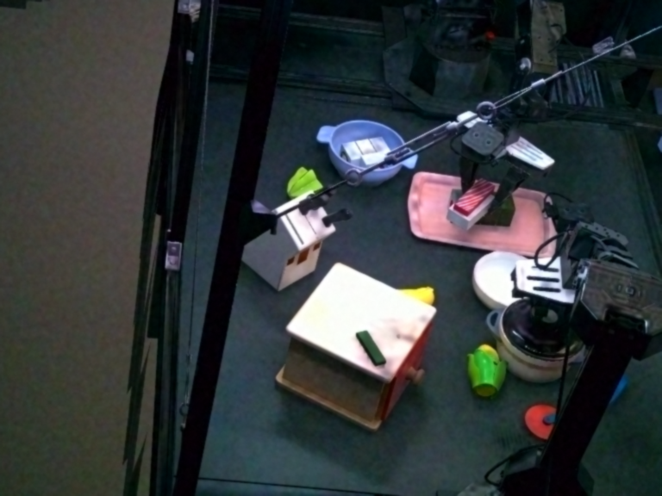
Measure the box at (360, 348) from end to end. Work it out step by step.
True span: about 18.6 cm
Edge pixels: (294, 316), (422, 379)
Apparent span = sqrt((422 - 294)^2 + (379 - 316)^2) = 143 px
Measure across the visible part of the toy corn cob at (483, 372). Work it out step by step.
True span: about 5.3 cm
Edge pixels: (474, 393), (490, 357)
Apparent span = sqrt((490 - 474)^2 + (393 - 357)^2) = 39 px
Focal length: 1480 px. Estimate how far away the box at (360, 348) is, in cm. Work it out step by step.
Distance from the camera = focal length * true span / apparent span = 1480 * 18.6 / 143 = 192.5 cm
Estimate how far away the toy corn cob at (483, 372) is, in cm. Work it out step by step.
Distance from the camera = focal length * true span / apparent span = 1480 * 5.3 / 39 = 201.1 cm
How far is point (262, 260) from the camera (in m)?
2.050
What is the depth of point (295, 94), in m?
2.390
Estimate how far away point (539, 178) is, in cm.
208.5
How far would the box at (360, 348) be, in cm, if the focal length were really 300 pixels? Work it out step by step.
Distance from the camera = focal length * true span / apparent span = 300 * 18.6 / 143 = 39.0 cm
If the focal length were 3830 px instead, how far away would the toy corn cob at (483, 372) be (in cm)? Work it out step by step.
Distance from the camera = focal length * true span / apparent span = 3830 * 5.3 / 39 = 520.5 cm
